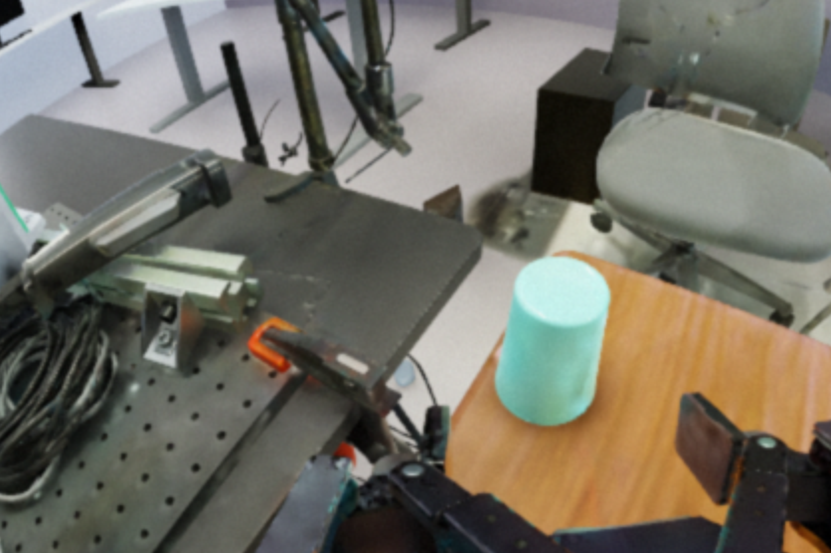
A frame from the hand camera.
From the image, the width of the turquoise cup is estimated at 1.6in.
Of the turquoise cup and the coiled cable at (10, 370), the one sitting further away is the coiled cable.
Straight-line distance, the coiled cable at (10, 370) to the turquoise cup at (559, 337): 15.1in.
